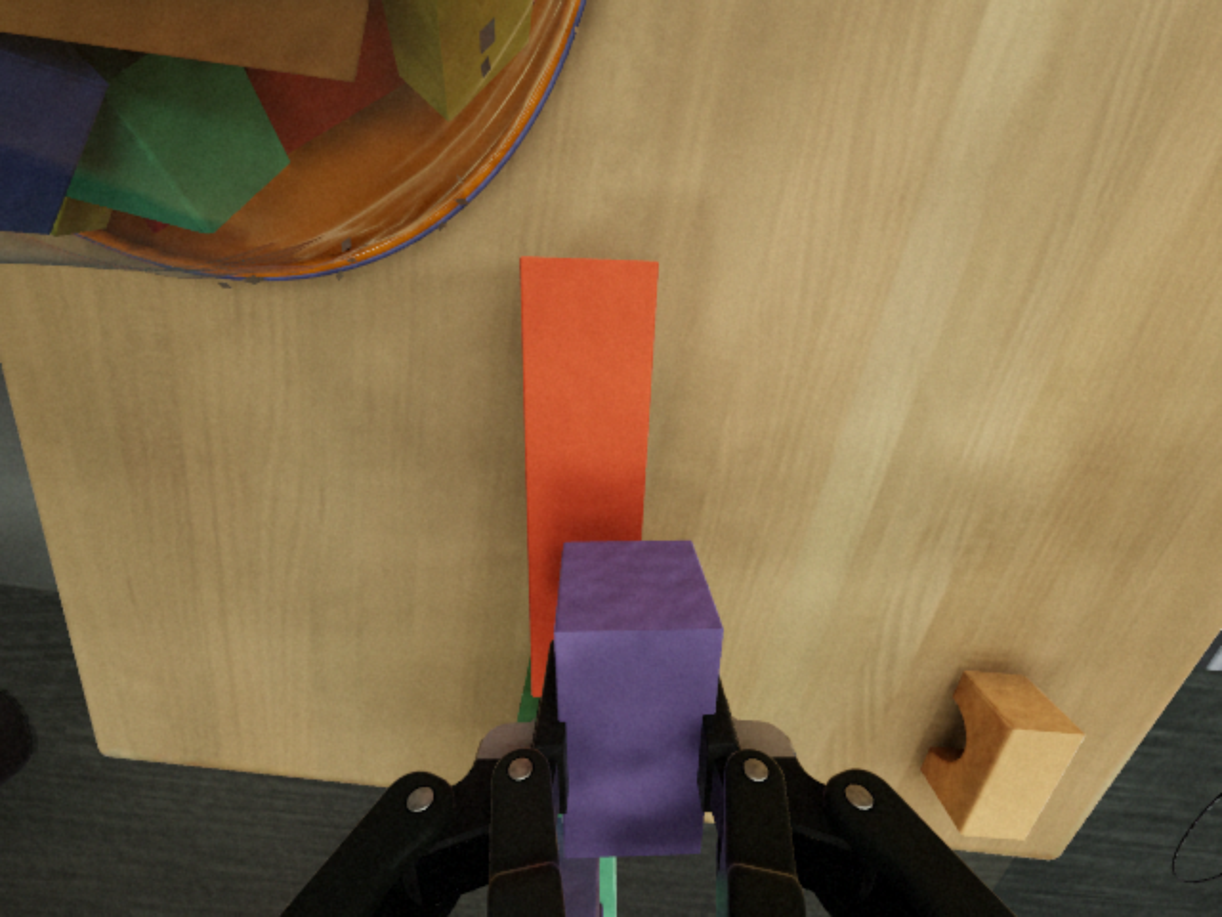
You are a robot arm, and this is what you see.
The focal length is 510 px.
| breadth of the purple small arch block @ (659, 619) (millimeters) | 36 |
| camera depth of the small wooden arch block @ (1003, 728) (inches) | 10 |
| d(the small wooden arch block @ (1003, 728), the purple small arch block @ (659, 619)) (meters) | 0.24 |
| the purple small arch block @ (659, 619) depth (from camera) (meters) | 0.11 |
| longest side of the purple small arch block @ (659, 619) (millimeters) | 82 |
